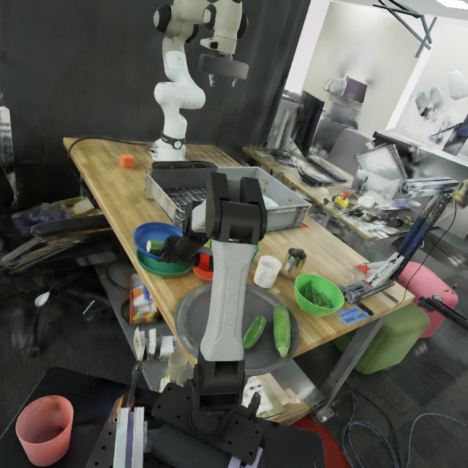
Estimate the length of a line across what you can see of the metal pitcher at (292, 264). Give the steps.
True size ≈ 11.0 cm
Edges: (287, 277), (299, 248)
Apparent size = √((299 − 287)² + (277 − 248)²) = 31 px
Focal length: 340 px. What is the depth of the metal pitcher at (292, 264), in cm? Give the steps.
Depth = focal length × true size ÷ apparent size = 340 × 11.0 ÷ 31 = 120.6 cm
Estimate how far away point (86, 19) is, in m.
1.541
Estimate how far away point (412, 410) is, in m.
1.772
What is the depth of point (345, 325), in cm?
104.5
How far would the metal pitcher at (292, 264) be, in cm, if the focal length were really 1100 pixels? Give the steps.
Depth = focal length × true size ÷ apparent size = 1100 × 11.0 ÷ 31 = 390.3 cm
